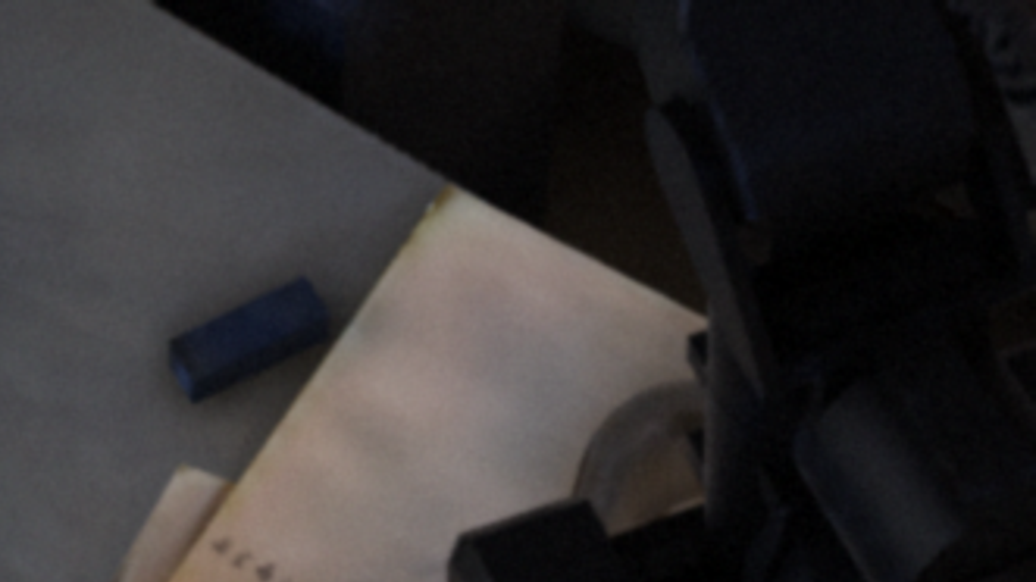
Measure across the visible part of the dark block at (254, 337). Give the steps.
Real size ≈ 4.7 cm
Opposite edges: (175, 377), (322, 303)
Size in the image = √((322 − 175)² + (377 − 303)²) = 165 px
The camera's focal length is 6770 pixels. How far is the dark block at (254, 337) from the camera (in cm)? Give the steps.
Distance = focal length × real size ÷ size in the image = 6770 × 4.7 ÷ 165 = 192.8 cm
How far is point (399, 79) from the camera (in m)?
2.088
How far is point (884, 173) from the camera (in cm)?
161.9
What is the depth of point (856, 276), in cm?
164.0
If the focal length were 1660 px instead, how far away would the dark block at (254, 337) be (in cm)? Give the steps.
Distance = focal length × real size ÷ size in the image = 1660 × 4.7 ÷ 165 = 47.3 cm
